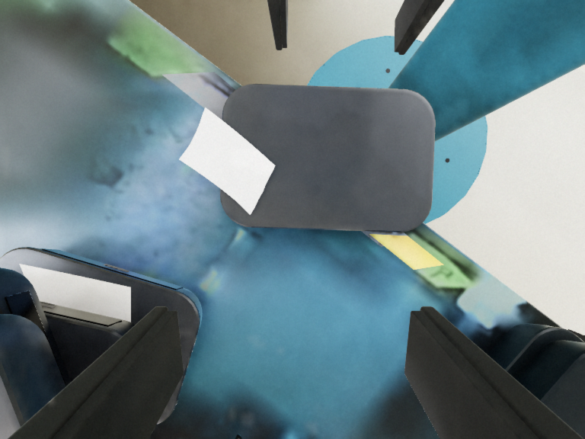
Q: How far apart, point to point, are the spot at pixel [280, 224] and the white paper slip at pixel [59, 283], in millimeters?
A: 174 millimeters
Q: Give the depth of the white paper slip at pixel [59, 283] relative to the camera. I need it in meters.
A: 0.188 meters
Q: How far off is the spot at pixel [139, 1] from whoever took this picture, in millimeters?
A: 973 millimeters
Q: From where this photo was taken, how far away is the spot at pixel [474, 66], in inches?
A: 12.2 inches
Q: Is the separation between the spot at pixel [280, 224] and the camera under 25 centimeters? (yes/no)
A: yes
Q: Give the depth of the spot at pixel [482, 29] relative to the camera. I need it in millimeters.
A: 278 millimeters
